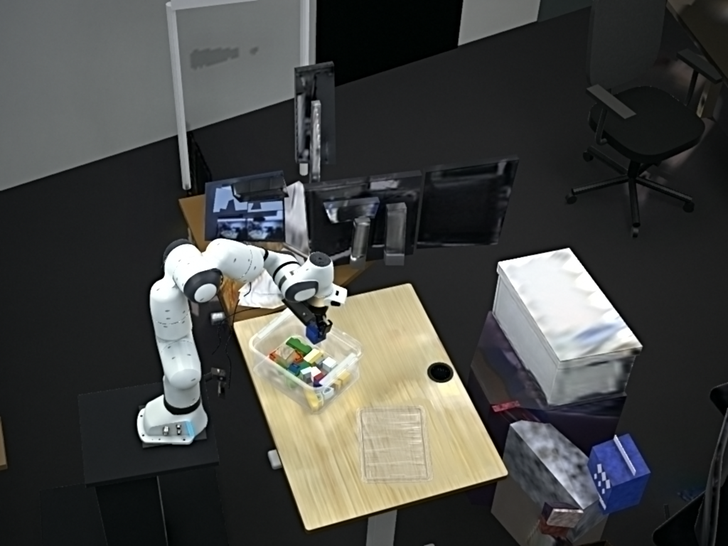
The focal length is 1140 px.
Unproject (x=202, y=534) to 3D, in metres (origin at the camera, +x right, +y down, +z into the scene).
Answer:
(-0.603, 0.977, 4.263)

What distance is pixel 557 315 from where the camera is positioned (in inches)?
156.28

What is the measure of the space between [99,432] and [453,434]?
1.15 metres

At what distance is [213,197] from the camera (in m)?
4.03

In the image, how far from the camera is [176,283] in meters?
3.27

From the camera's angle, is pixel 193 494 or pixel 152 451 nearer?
pixel 152 451

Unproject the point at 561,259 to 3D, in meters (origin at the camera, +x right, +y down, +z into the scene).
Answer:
(0.720, -0.051, 4.167)

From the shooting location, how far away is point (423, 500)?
3587 mm

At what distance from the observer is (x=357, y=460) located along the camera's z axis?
12.041 feet

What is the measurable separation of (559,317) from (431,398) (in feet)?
1.75

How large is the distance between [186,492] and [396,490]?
1128 millimetres

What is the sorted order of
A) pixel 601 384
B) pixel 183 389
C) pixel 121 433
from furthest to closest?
pixel 601 384 → pixel 121 433 → pixel 183 389

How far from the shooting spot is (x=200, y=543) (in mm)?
4238

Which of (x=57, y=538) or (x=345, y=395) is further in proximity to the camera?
(x=57, y=538)

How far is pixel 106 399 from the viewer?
378.6 cm

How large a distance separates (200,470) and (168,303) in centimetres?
138.0

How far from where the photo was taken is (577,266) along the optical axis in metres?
4.14
